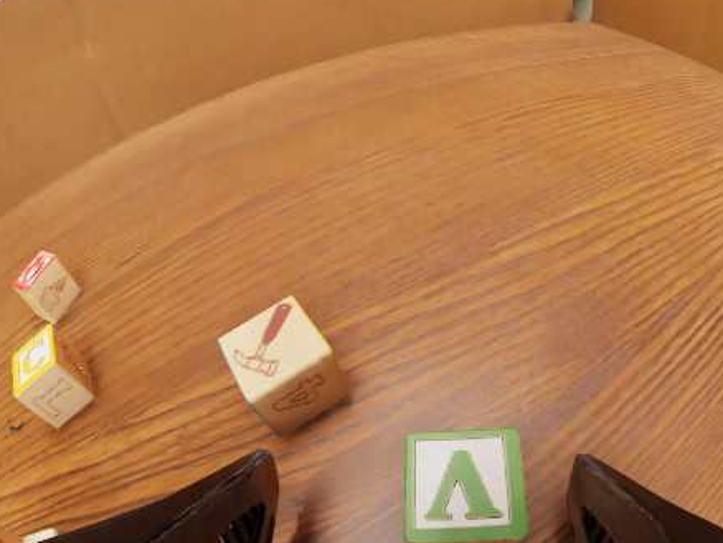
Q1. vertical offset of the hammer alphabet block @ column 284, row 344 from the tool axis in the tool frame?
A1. Up 1.9 cm.

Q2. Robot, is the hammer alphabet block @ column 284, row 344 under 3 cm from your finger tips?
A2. No.

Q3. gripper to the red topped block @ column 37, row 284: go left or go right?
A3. Left.

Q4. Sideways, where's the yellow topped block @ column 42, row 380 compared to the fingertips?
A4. Left 15.8 cm.

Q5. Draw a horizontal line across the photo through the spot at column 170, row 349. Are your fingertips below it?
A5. Yes.

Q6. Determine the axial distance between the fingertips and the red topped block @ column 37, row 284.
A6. 7.0 cm.

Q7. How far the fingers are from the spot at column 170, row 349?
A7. 13.0 cm.

